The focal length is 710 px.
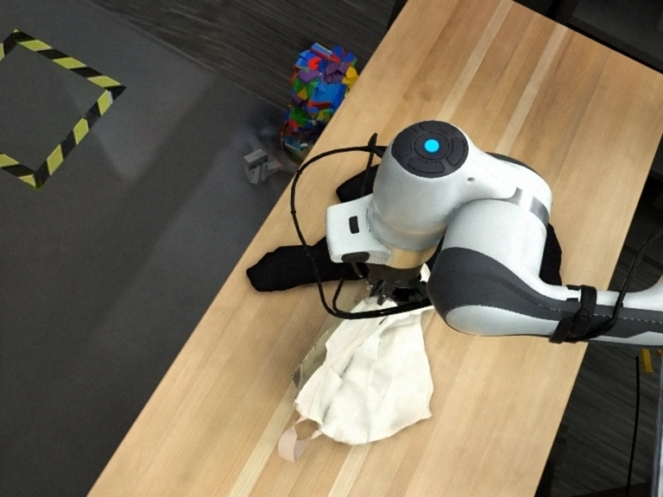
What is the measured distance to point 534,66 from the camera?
58.55 inches

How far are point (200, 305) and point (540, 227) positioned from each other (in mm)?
1680

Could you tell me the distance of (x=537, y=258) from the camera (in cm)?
66.4

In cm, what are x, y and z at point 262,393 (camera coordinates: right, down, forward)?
(-10.8, 23.0, 111.8)

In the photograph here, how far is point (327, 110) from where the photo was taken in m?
2.23

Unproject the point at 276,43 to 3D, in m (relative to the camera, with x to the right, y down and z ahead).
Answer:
(-0.211, -0.790, 2.730)

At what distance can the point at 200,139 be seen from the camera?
8.176ft

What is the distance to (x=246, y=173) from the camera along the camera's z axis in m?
2.43

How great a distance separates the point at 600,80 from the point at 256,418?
3.297ft

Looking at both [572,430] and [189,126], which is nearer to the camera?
[572,430]

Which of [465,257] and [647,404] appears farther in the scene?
[647,404]

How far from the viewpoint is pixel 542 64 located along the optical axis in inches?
58.79

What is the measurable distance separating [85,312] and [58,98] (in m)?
0.81

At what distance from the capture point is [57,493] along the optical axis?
1.94 meters

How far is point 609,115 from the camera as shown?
1.46 m

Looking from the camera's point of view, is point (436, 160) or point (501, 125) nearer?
point (436, 160)

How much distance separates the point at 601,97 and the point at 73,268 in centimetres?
160.1

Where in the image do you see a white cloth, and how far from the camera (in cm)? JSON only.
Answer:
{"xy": [357, 364], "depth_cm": 109.2}
